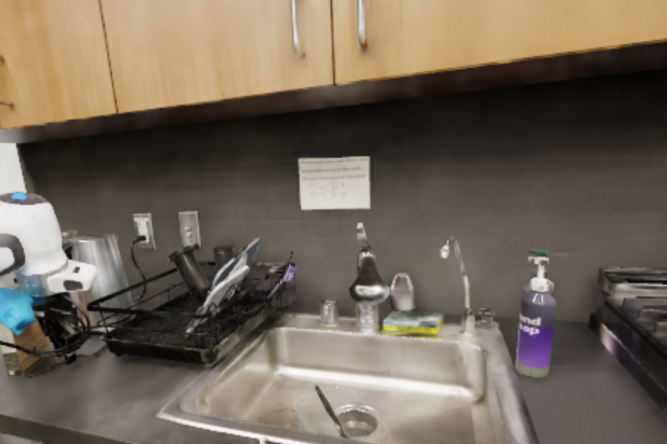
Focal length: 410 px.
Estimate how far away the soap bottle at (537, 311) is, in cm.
70.4
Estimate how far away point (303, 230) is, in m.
1.074
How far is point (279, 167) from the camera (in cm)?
105.2
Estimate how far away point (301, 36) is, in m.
0.675
